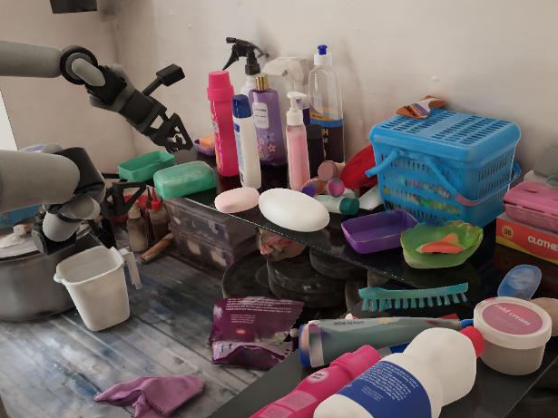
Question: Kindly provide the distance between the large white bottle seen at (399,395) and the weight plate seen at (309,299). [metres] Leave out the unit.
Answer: 0.6

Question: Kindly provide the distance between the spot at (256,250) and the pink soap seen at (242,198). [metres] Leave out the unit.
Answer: 0.4

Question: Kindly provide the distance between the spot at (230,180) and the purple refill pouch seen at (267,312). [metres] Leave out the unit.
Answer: 0.3

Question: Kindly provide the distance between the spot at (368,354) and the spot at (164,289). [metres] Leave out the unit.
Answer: 0.9

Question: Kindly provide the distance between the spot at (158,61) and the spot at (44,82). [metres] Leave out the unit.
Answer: 0.3

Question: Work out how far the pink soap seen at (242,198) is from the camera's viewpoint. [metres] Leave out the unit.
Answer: 1.2

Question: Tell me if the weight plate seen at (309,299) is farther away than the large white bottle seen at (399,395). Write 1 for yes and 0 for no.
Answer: 1

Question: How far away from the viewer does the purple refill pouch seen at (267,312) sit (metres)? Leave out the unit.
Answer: 1.3

